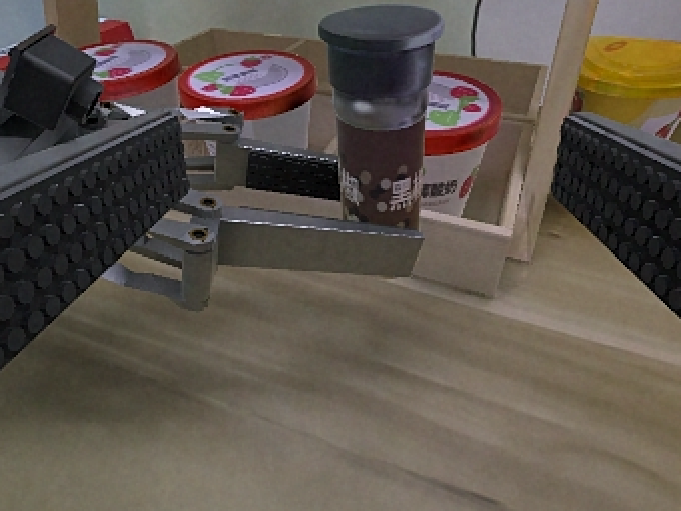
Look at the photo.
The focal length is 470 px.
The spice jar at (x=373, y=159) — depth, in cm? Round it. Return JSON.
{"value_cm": 17}

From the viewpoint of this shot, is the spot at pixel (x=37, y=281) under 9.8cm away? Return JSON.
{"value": true}

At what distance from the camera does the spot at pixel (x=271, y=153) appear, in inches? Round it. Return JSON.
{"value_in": 8}

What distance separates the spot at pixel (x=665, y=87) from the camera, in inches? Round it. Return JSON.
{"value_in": 10}

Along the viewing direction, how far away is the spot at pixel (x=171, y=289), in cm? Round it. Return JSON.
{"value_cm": 17}

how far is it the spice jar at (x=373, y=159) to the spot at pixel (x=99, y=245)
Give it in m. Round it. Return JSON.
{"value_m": 0.11}

